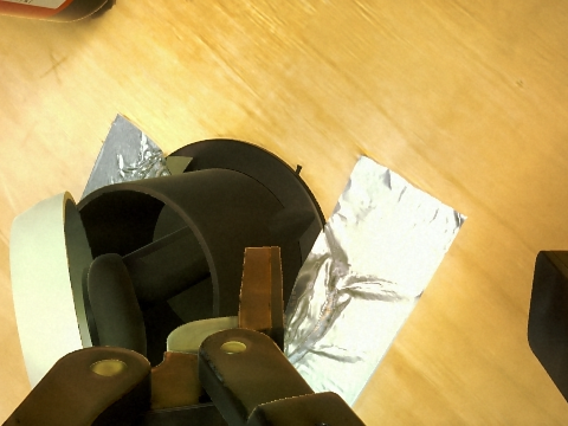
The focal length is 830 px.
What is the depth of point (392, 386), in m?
0.337
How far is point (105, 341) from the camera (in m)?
0.291
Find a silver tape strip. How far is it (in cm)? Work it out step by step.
Position in the image: (357, 308)
Edges: (308, 255), (410, 314)
Apparent size = √((410 − 308)² + (314 − 255)²) = 118 px
Actual size ≈ 4.7 cm
Depth = focal length × actual size ÷ apparent size = 830 × 4.7 ÷ 118 = 33.1 cm
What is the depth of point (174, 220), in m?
0.377
